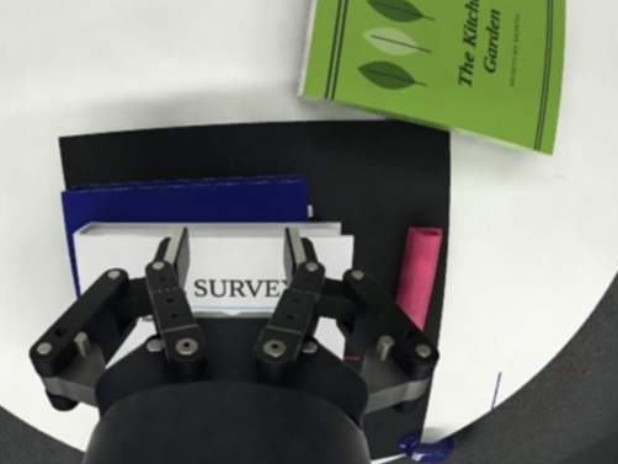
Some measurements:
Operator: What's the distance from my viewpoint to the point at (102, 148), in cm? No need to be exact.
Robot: 32 centimetres
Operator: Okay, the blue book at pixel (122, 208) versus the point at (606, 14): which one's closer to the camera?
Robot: the blue book at pixel (122, 208)
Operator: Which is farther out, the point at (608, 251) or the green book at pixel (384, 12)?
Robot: the point at (608, 251)
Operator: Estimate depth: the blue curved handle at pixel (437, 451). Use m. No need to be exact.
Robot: 0.46 metres
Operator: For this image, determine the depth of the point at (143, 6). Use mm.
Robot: 296 millimetres
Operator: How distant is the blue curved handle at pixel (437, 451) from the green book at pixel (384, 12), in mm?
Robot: 500 millimetres
